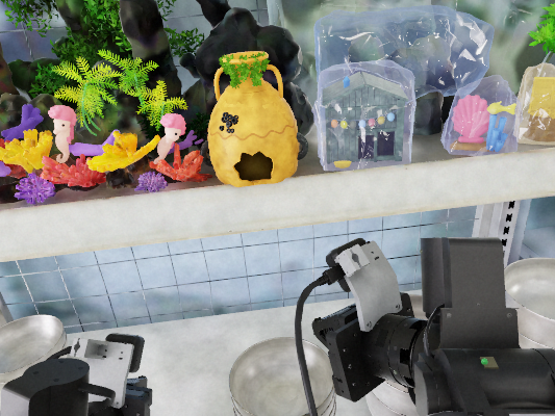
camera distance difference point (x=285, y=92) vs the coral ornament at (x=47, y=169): 6.0 centimeters
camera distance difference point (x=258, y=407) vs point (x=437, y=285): 20.1 centimeters
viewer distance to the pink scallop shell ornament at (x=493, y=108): 36.0 centimeters
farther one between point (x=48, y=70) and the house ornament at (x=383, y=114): point (x=48, y=70)
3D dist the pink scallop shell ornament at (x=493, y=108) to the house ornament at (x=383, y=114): 8.9 centimeters
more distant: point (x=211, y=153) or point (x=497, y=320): point (x=211, y=153)
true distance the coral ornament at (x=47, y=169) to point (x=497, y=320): 35.6 centimeters
